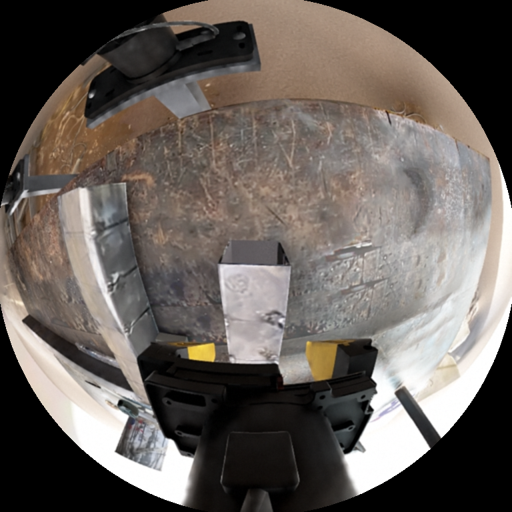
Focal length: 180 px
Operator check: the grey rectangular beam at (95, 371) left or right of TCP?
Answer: Left.
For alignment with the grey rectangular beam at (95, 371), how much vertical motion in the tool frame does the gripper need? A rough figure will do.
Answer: Down 5 inches.
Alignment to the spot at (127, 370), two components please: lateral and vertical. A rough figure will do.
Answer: Left 7 inches; down 2 inches.
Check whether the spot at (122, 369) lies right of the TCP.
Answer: No.
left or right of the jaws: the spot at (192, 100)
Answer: Left.
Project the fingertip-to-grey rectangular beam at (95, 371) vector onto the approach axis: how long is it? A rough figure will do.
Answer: 2 inches.
